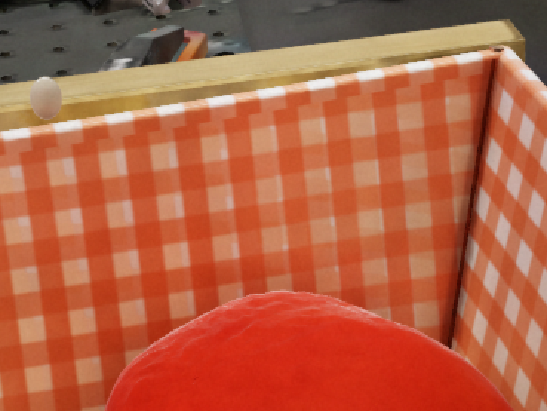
Q1. How far apart are pixel (180, 260) and pixel (513, 330) in real space, point to point? (Unit: inches)
A1. approx. 3 inches

Q2. pixel (344, 79) further than 20 inches from cam
A2. no

Q3. Which one's further back, pixel (180, 260) or pixel (79, 24)?
A3. pixel (79, 24)

Q4. Check if pixel (91, 48) is closer to camera than pixel (467, 242).
A4. no

